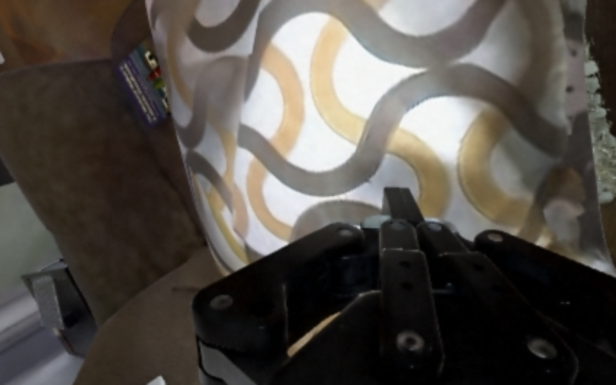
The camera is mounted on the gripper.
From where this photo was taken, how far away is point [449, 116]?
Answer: Around 10 in
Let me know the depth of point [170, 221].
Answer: Around 39 in
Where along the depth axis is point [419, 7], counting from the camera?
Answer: Around 9 in
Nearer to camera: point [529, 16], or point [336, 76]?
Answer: Point [529, 16]
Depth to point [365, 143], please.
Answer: Around 11 in
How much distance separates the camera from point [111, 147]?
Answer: Around 37 in
